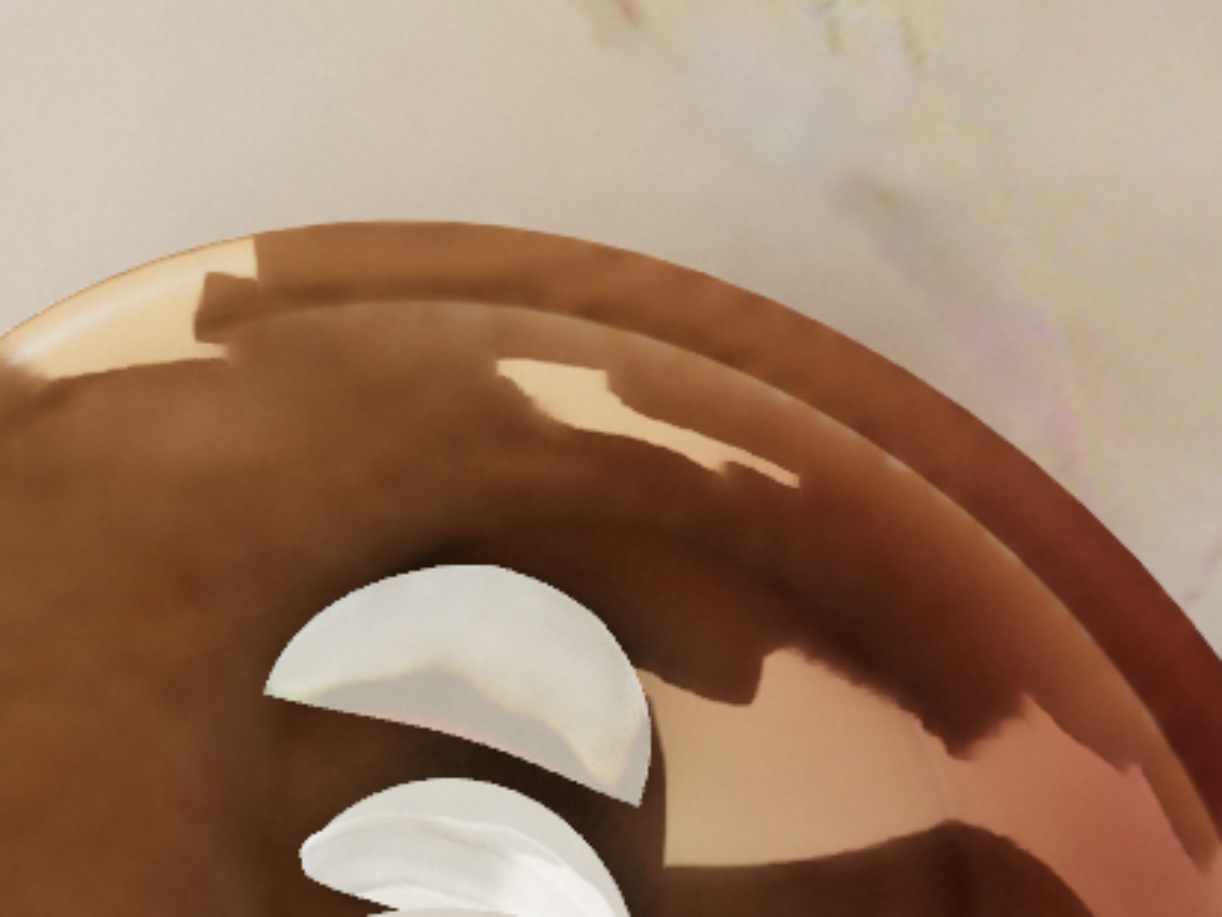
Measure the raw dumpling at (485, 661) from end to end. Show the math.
True size ≈ 5.7 cm
Edge pixels: (321, 612), (647, 710)
Size in pixels = √((647 - 321)² + (710 - 612)²) = 340 px
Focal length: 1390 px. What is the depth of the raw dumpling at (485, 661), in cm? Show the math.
Distance from the camera = focal length × true size / size in pixels = 1390 × 5.7 / 340 = 23.3 cm
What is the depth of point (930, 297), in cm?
20.8
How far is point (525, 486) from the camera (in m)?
0.229
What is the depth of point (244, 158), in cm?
24.3
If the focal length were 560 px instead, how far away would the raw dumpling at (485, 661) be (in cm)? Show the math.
Distance from the camera = focal length × true size / size in pixels = 560 × 5.7 / 340 = 9.4 cm
